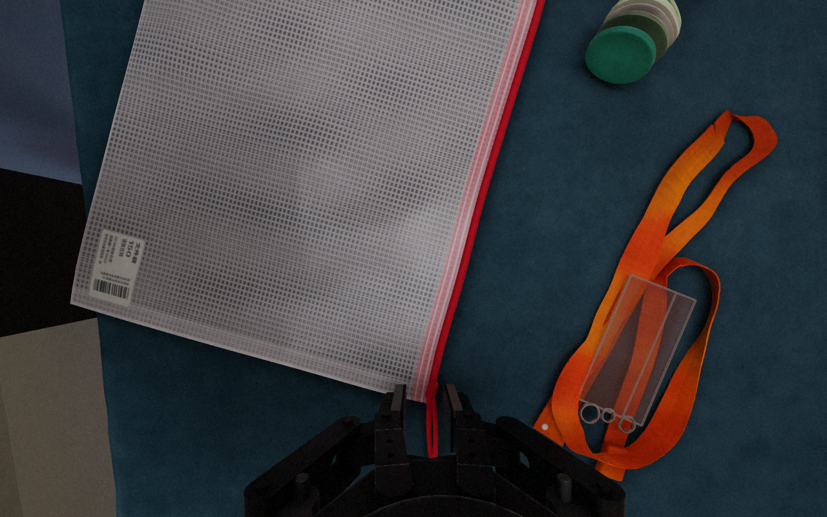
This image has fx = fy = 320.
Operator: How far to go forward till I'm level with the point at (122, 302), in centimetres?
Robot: The point at (122, 302): 1.5 cm.
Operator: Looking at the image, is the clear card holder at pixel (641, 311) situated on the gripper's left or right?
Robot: That's right.
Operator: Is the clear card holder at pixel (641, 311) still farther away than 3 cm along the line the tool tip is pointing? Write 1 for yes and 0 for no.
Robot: 0
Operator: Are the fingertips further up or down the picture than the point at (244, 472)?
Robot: In the picture, the fingertips appear further up.
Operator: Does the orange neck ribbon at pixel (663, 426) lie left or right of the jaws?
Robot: Right, as far as I can tell.
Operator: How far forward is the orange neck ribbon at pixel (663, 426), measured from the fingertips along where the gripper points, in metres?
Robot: The orange neck ribbon at pixel (663, 426) is 0.010 m ahead.
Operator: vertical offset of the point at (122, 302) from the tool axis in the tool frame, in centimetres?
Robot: In the gripper's own frame, the vertical correction needed to align with the point at (122, 302) is 6.0 cm up.
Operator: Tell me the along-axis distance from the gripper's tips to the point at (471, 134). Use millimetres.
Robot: Still 14 mm.
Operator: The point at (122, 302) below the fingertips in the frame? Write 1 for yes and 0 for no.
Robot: 0.
